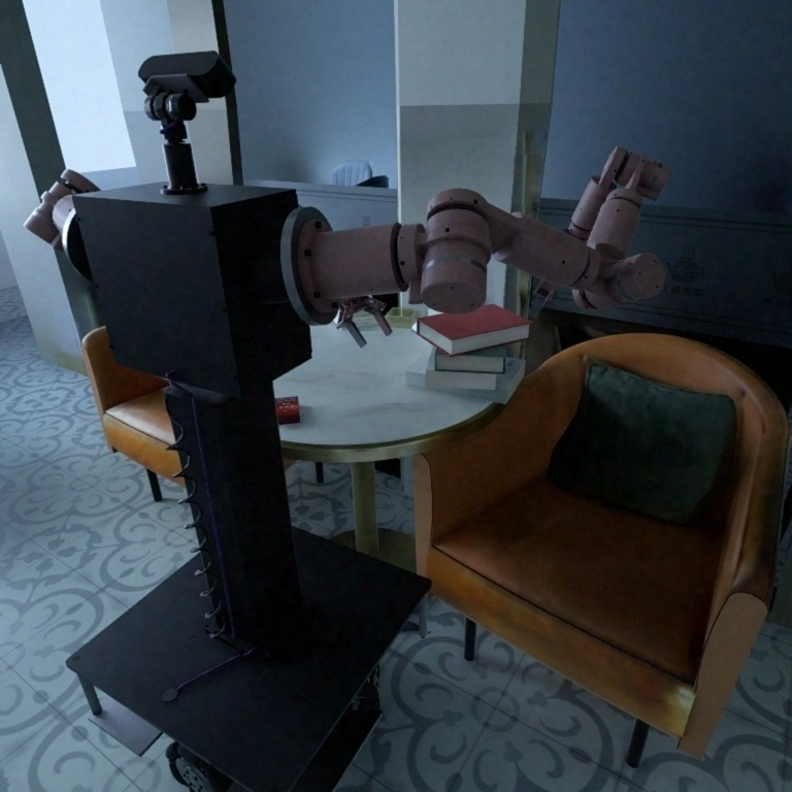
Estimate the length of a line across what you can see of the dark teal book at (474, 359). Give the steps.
Physical size ≈ 15.0 cm
Edge pixels: (435, 359), (505, 359)
Size in pixels = 505 − 435 = 70 px
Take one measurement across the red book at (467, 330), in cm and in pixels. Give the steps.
Physical size ≈ 23.8 cm
Edge pixels: (424, 339), (528, 319)
Size in pixels = √((528 − 424)² + (339 − 319)²) = 106 px
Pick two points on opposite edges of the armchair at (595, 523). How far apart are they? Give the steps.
Physical size ≈ 84.6 cm
Edge pixels: (534, 659), (679, 337)
Size in pixels = √((679 − 534)² + (659 − 337)²) = 353 px
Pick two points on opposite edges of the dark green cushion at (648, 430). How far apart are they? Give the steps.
Physical size ≈ 32.3 cm
Edge pixels: (627, 510), (661, 384)
Size in pixels = √((661 − 627)² + (510 − 384)²) = 131 px
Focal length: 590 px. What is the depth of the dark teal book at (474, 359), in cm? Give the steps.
Depth = focal length × physical size ÷ size in pixels = 590 × 15.0 ÷ 70 = 126.4 cm
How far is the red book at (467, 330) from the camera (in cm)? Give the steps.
Depth = focal length × physical size ÷ size in pixels = 590 × 23.8 ÷ 106 = 132.5 cm
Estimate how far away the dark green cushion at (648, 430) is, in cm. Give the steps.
Depth = focal length × physical size ÷ size in pixels = 590 × 32.3 ÷ 131 = 145.5 cm
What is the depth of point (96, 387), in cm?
200.6
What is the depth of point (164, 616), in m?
1.306
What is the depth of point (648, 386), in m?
1.471
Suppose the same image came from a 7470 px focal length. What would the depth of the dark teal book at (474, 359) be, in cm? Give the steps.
Depth = focal length × physical size ÷ size in pixels = 7470 × 15.0 ÷ 70 = 1600.7 cm
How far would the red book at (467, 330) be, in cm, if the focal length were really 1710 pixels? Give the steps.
Depth = focal length × physical size ÷ size in pixels = 1710 × 23.8 ÷ 106 = 383.9 cm
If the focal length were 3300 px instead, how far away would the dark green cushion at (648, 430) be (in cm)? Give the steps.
Depth = focal length × physical size ÷ size in pixels = 3300 × 32.3 ÷ 131 = 813.7 cm
